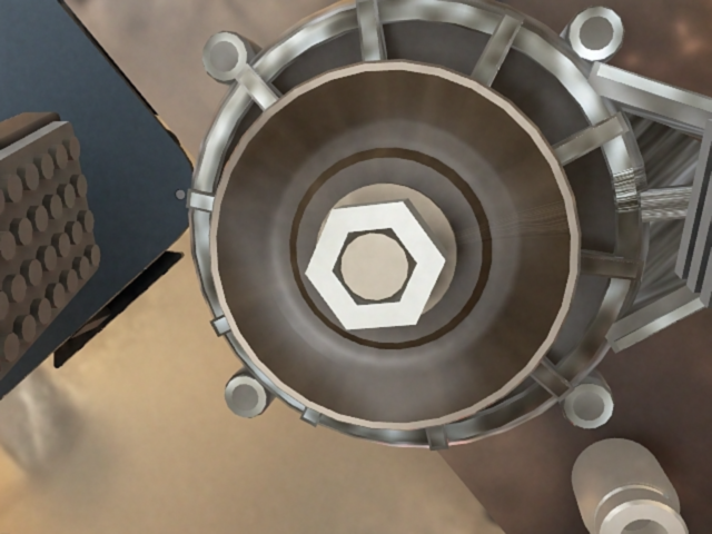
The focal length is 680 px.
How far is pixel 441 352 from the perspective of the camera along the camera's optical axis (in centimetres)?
14.1

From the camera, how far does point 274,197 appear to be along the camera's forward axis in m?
0.142

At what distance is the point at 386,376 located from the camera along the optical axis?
144 mm

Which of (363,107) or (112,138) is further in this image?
(112,138)

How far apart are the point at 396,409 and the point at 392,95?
0.064 metres

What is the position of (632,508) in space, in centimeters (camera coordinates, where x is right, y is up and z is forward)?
(8.0, -7.0, 19.6)

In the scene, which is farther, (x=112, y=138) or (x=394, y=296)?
(x=112, y=138)

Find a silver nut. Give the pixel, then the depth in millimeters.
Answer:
(338,234), 119 millimeters

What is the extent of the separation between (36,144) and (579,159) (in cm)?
12.8

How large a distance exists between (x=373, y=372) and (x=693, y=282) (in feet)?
0.233

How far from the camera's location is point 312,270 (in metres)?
0.121

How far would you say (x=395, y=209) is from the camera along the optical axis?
0.117 metres

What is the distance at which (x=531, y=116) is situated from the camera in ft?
0.552

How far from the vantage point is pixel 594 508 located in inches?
8.24

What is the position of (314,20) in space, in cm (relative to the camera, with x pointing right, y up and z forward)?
(-1.0, 6.2, 17.0)

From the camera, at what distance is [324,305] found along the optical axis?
0.142 meters

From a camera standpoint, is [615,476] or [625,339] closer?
[625,339]
